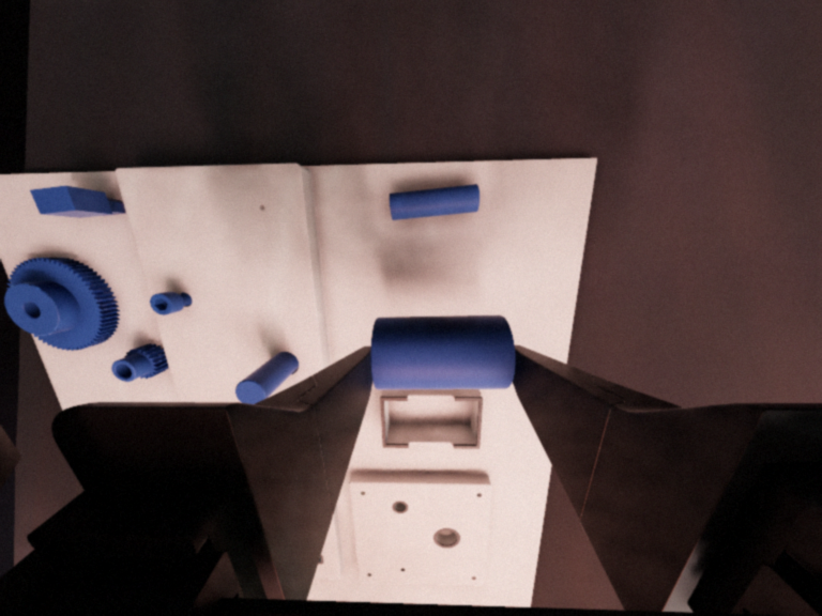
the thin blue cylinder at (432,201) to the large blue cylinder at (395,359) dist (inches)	3
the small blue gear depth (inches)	7
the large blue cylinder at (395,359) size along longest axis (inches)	2
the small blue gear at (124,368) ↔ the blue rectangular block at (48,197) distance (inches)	4
